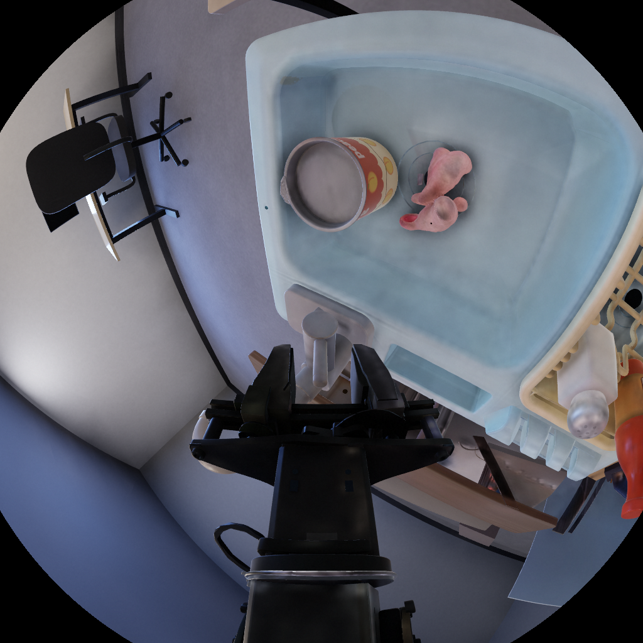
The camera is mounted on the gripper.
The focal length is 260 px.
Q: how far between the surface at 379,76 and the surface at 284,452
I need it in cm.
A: 22.4
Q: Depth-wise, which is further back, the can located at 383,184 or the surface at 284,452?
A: can located at 383,184
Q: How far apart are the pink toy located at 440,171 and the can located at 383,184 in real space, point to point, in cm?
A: 3.9
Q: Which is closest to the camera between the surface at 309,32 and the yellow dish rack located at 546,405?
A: surface at 309,32
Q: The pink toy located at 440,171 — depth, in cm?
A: 12.9
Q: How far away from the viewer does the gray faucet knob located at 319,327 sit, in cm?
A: 16.6
